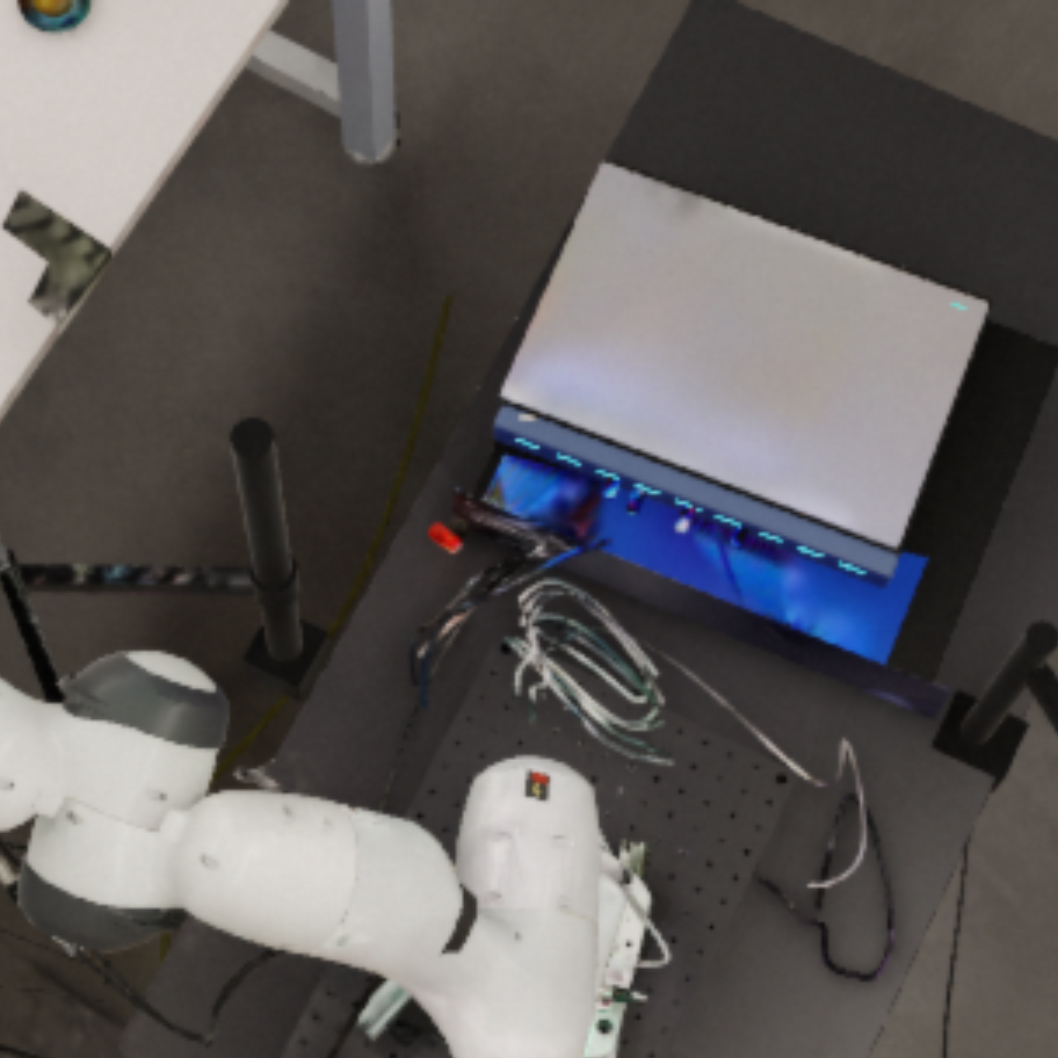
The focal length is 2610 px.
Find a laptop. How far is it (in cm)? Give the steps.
Location: (701, 294)
Edges: (539, 306), (937, 452)
Apparent size = √((937 − 539)² + (452 − 306)²) = 424 px
Real size ≈ 38.6 cm
Distance from the camera = focal length × real size ÷ apparent size = 2610 × 38.6 ÷ 424 = 237.6 cm
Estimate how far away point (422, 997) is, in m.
1.898
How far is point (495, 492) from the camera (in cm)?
238.2
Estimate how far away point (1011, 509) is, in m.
2.469
